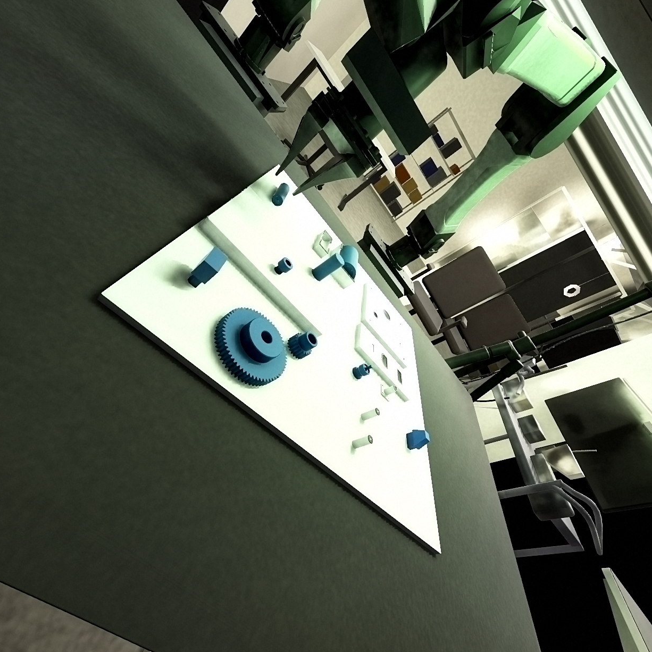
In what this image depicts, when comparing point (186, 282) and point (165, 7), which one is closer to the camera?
point (186, 282)

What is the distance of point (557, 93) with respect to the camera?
1.310 feet

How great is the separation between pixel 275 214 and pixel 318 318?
15.7 centimetres

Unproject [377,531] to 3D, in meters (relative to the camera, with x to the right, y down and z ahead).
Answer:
(0.045, 0.179, 0.273)

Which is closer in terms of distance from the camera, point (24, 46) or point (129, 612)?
point (129, 612)

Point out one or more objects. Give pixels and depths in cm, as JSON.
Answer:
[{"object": "large blue gear", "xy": [262, 349], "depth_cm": 22.4}, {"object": "light stand", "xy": [508, 348], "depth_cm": 73.1}, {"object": "small blue gear", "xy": [305, 345], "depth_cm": 27.7}]

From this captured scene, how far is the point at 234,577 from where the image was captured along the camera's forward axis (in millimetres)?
166

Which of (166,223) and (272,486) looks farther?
(166,223)

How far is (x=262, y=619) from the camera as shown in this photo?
16.8 centimetres

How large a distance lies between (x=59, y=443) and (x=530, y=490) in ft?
4.24

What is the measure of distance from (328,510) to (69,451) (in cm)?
17.6

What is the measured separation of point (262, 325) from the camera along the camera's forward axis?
236 mm

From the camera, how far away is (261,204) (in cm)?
33.9

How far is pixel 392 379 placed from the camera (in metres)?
0.41

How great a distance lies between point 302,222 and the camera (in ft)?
1.45

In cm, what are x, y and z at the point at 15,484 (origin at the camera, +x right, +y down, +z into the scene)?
(-12.0, 6.1, 12.0)

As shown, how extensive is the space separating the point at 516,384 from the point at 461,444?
108.0 centimetres

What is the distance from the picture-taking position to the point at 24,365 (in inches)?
5.45
